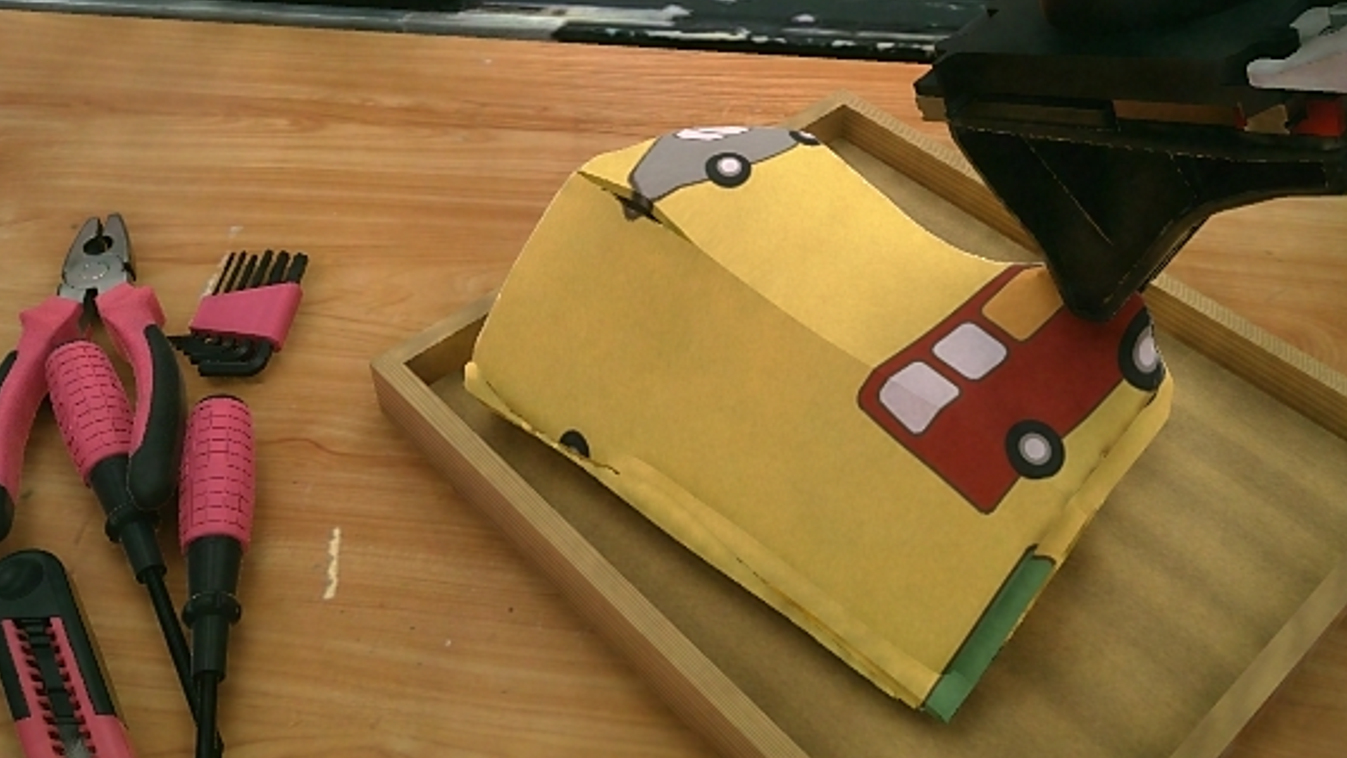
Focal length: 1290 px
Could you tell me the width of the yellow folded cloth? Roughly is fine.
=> Something like 12 cm.
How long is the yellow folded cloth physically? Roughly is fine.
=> I'd say 18 cm.
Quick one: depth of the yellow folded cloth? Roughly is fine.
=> It's 35 cm away.
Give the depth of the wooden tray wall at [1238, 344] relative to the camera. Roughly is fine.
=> 43 cm from the camera.
